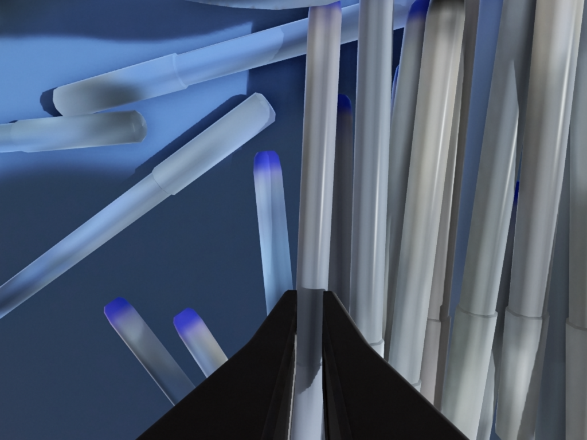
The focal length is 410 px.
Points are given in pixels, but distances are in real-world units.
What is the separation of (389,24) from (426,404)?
0.088m

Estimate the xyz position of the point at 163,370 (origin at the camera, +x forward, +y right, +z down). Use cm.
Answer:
(13.9, -4.5, 5.2)

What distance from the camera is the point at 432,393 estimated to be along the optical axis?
11.7cm

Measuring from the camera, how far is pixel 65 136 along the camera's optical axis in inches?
5.03

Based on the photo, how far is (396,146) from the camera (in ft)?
0.355

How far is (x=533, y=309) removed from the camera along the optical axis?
104mm

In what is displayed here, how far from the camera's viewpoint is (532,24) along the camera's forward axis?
0.301 feet

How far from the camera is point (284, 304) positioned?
101mm

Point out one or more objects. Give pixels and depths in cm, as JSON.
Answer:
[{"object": "white pen", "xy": [432, 103], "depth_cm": 9.9}]

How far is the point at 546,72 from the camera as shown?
9.0cm

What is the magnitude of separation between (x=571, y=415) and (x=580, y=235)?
47 mm

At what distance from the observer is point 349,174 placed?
0.386 ft

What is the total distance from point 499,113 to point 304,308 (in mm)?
70

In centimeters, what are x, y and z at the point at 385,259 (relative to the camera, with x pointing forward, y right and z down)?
(11.3, 2.5, 1.1)

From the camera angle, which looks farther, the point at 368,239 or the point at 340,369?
the point at 368,239

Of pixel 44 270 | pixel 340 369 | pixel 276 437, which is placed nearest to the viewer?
pixel 340 369

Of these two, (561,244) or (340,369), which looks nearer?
(340,369)

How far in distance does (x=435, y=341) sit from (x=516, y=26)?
82 mm
